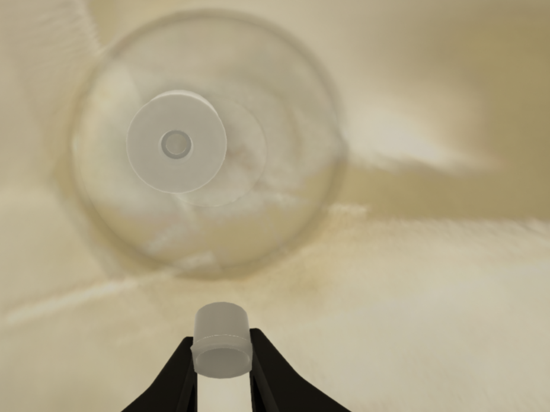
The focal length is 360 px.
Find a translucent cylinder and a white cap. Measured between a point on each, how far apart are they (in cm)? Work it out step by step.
Translucent cylinder: pixel (223, 331), depth ~ 9.4 cm
White cap: pixel (154, 120), depth ~ 19.0 cm
Offset in the image plane ~ 8.4 cm
Depth offset = 19.0 - 9.4 = 9.6 cm
Distance = sqrt(offset in the image plane**2 + depth offset**2) = sqrt(8.4**2 + 9.6**2) = 12.8 cm
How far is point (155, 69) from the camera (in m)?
0.227
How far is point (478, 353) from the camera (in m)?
0.112
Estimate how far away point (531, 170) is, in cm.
9.5
